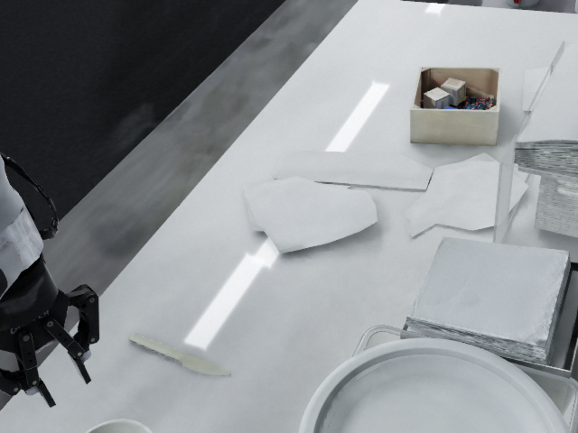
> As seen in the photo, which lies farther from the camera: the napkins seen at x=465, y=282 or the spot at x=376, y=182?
The spot at x=376, y=182.
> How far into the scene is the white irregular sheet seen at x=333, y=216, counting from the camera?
Approximately 37.6 inches.
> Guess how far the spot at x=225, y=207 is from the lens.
Approximately 40.6 inches.
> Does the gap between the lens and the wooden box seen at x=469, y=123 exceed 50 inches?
No.
